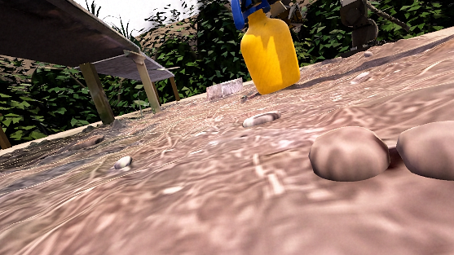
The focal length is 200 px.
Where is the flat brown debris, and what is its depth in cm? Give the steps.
Location: (85, 144)
Edges: (67, 149), (104, 137)
Size in pixels = sqrt((104 - 67)^2 + (149 - 137)^2) = 39 px
Actual size: about 8.7 cm
Depth = focal length * actual size / size in pixels = 200 * 8.7 / 39 = 44.6 cm
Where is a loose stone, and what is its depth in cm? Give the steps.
Location: (260, 120)
Edges: (242, 124), (281, 113)
Size in pixels = sqrt((281 - 242)^2 + (124 - 113)^2) = 41 px
Actual size: about 4.8 cm
Depth = focal length * actual size / size in pixels = 200 * 4.8 / 41 = 23.4 cm
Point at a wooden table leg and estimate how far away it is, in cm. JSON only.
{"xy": [147, 85], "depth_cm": 122.7}
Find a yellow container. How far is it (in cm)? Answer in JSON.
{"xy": [263, 63], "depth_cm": 51.5}
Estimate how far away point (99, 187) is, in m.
0.163
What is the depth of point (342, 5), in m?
0.618
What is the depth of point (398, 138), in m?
0.082
